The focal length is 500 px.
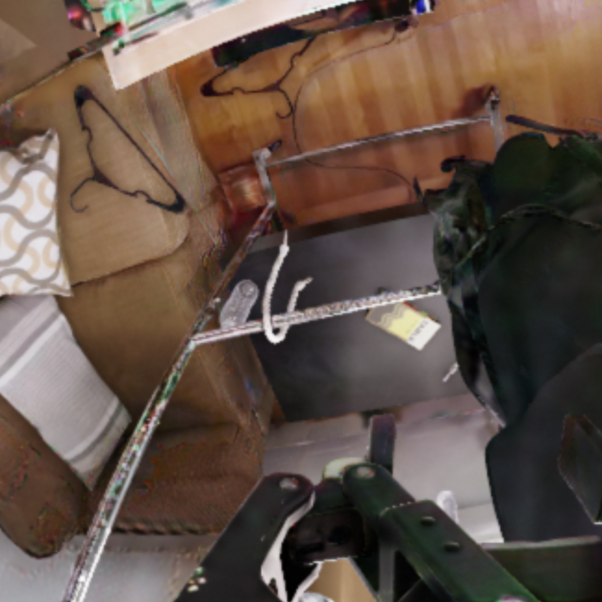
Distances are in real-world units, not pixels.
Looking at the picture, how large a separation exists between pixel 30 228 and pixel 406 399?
1134 mm

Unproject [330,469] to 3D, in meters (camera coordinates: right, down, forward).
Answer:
(0.007, 0.045, 0.127)

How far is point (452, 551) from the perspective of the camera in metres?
0.075

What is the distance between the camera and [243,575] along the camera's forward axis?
0.262ft

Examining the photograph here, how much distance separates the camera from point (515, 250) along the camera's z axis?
2.062 ft

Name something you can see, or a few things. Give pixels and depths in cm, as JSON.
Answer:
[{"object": "grey striped cushion", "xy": [87, 423], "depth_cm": 144.0}, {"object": "small rectangular box", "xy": [421, 323], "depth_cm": 124.1}]

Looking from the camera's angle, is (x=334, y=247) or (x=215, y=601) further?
(x=334, y=247)

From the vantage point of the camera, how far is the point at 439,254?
0.783 m

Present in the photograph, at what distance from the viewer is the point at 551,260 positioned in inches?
21.00

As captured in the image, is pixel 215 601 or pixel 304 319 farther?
pixel 304 319

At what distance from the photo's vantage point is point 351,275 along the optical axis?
1.227 metres

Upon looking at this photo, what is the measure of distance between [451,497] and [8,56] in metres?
1.401

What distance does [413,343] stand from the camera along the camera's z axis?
4.179ft

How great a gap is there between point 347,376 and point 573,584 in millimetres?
1326

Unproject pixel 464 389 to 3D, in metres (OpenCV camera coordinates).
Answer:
(0.466, 0.253, 1.346)

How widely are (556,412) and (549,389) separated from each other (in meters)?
0.024

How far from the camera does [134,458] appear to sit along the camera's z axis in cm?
63.2
